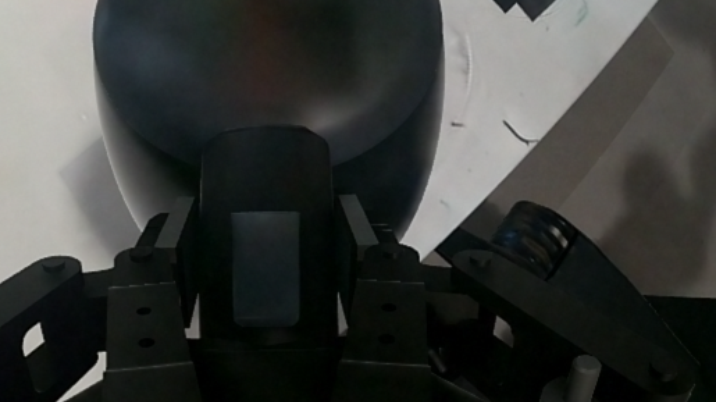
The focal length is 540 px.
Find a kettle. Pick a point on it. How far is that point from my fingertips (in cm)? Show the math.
Where the fingertips would meet: pixel (267, 235), depth ~ 15.2 cm
Kettle: pixel (237, 63), depth ~ 14.9 cm
Ahead = object depth - fingertip depth = 14.9 - 15.2 = -0.3 cm
Right of the fingertips ~ -0.8 cm
Down from the fingertips ~ -4.8 cm
Straight-line distance = sqrt(ahead**2 + right**2 + down**2) = sqrt((-0.3)**2 + (-0.8)**2 + (-4.8)**2) = 4.9 cm
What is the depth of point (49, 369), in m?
0.098
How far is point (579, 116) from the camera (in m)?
1.266
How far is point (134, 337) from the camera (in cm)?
7.4
